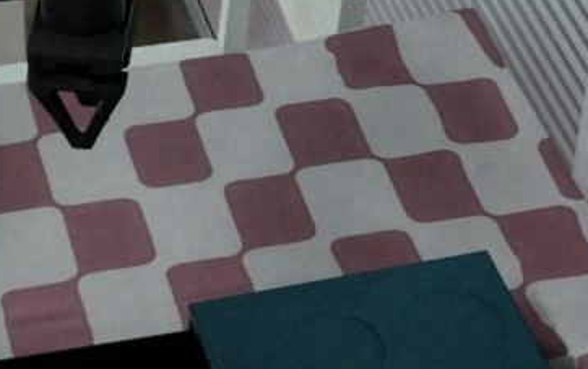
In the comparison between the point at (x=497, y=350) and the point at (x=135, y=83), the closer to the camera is the point at (x=497, y=350).
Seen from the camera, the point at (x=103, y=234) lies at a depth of 1.90m.
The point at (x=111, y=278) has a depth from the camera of 1.86m.
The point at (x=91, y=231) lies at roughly 1.90m from the camera.
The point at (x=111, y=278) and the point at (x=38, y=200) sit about 0.11m from each other.
